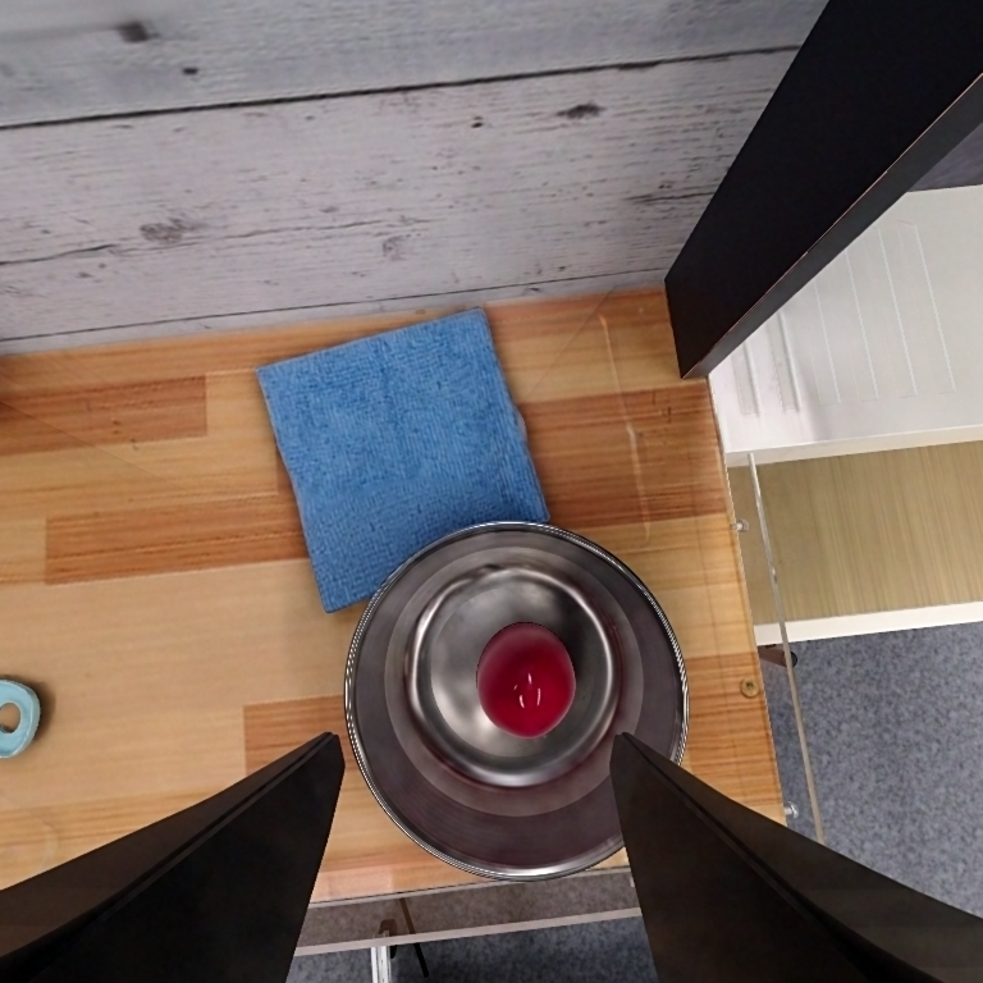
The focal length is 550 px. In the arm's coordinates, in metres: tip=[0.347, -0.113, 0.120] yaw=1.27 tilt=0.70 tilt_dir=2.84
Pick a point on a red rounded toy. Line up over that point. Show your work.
Red rounded toy: pixel (531, 653)
Going straight down, the gripper lands at: (484, 667)
Gap right in the picture ≈ 0.017 m
Gap up in the picture ≈ 0.006 m
Picture right, in the arm's axes = (cos(yaw), sin(yaw)) = (cos(1.27), sin(1.27)) = (0.296, 0.955)
Picture up, in the arm's axes = (-sin(yaw), cos(yaw)) = (-0.955, 0.296)
Move = gap right × picture right + gap up × picture up = 0.017 × (0.296, 0.955) + 0.006 × (-0.955, 0.296) = (-0.001, 0.018) m
New position = tip + move = (0.347, -0.113) + (-0.001, 0.018) = (0.346, -0.095) m
Length of the move = √((-0.001)² + 0.018²) = 0.018 m
Lined up before the move (within 0.02 m)? 0.018 < 0.02, so yes
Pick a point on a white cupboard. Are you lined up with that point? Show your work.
White cupboard: pixel (828, 627)
Going straight down, the gripper lands at: (484, 667)
Gap right in the picture ≈ 0.214 m
Gap up in the picture ≈ 0.001 m
Picture right, in the arm's axes = (cos(yaw), sin(yaw)) = (cos(1.27), sin(1.27)) = (0.296, 0.955)
Picture up, in the arm's axes = (-sin(yaw), cos(yaw)) = (-0.955, 0.296)
Move = gap right × picture right + gap up × picture up = 0.214 × (0.296, 0.955) + 0.001 × (-0.955, 0.296) = (0.062, 0.205) m
New position = tip + move = (0.347, -0.113) + (0.062, 0.205) = (0.409, 0.092) m
Length of the move = √(0.062² + 0.205²) = 0.214 m
Lined up (within 0.02 m)? 0.214 ≥ 0.02, so no
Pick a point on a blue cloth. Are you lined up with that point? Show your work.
Blue cloth: pixel (369, 416)
Going straight down, the gripper lands at: (484, 667)
Gap right in the picture ≈ -0.051 m
Gap up in the picture ≈ 0.103 m
Picture right, in the arm's axes = (cos(yaw), sin(yaw)) = (cos(1.27), sin(1.27)) = (0.296, 0.955)
Picture up, in the arm's axes = (-sin(yaw), cos(yaw)) = (-0.955, 0.296)
Move = gap right × picture right + gap up × picture up = -0.051 × (0.296, 0.955) + 0.103 × (-0.955, 0.296) = (-0.113, -0.018) m
New position = tip + move = (0.347, -0.113) + (-0.113, -0.018) = (0.234, -0.131) m
Length of the move = √((-0.113)² + (-0.018)²) = 0.114 m
Lined up (within 0.02 m)? 0.114 ≥ 0.02, so no
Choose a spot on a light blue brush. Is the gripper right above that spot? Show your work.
Light blue brush: pixel (26, 694)
Going straight down, the gripper lands at: (484, 667)
Gap right in the picture ≈ -0.189 m
Gap up in the picture ≈ -0.014 m
Picture right, in the arm's axes = (cos(yaw), sin(yaw)) = (cos(1.27), sin(1.27)) = (0.296, 0.955)
Picture up, in the arm's axes = (-sin(yaw), cos(yaw)) = (-0.955, 0.296)
Move = gap right × picture right + gap up × picture up = -0.189 × (0.296, 0.955) + (-0.014) × (-0.955, 0.296) = (-0.043, -0.185) m
New position = tip + move = (0.347, -0.113) + (-0.043, -0.185) = (0.304, -0.298) m
Length of the move = √((-0.043)² + (-0.185)²) = 0.190 m
Lined up (within 0.02 m)? 0.190 ≥ 0.02, so no
